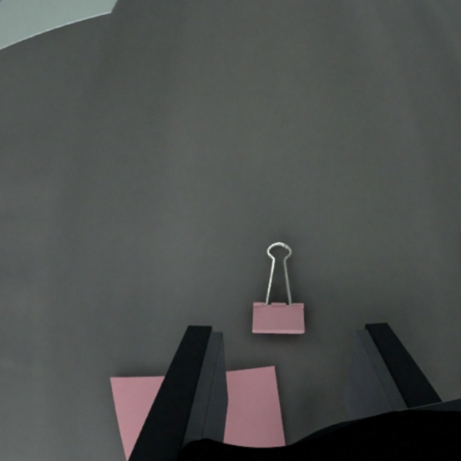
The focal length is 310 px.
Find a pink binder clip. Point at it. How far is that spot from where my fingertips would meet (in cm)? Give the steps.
Where the fingertips would meet: at (288, 368), depth ≈ 8.4 cm
Pink binder clip: at (268, 323), depth ≈ 12.1 cm
Forward = object depth − fingertip depth = 12.1 − 8.4 = 3.7 cm
Right of the fingertips ≈ -0.5 cm
Down from the fingertips ≈ -0.4 cm
Total distance = √(forward² + right² + down²) = √(3.7² + (-0.5)² + (-0.4)²) = 3.8 cm
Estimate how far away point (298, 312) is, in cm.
12.5
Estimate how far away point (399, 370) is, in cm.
6.1
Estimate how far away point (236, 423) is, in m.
0.118
